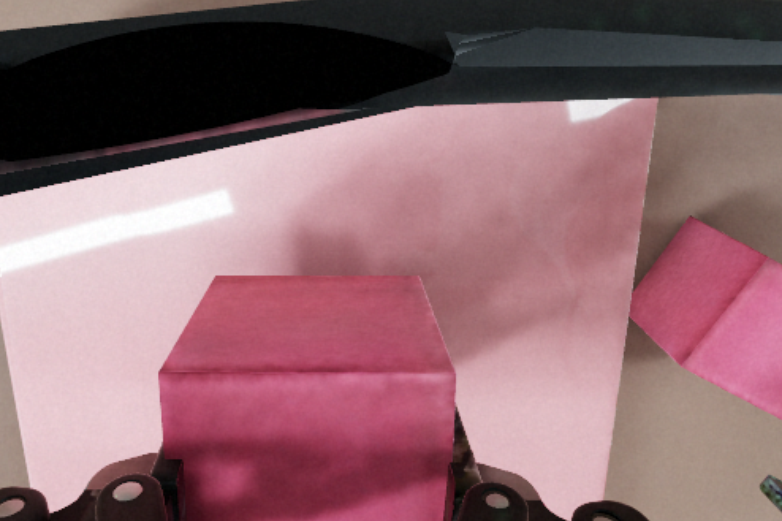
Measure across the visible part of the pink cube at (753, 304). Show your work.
Real span: about 6.0 cm
Edges: (709, 381), (778, 263)
Span in pixels = sqrt((778 - 709)^2 + (381 - 263)^2) = 137 px
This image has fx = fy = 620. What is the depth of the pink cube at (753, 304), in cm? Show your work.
Depth = focal length * real span / span in pixels = 620 * 6.0 / 137 = 27.2 cm
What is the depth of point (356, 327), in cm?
14.7
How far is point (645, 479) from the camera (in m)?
0.37
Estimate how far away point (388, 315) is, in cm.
15.4
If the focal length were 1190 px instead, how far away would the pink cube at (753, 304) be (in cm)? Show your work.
Depth = focal length * real span / span in pixels = 1190 * 6.0 / 137 = 52.1 cm
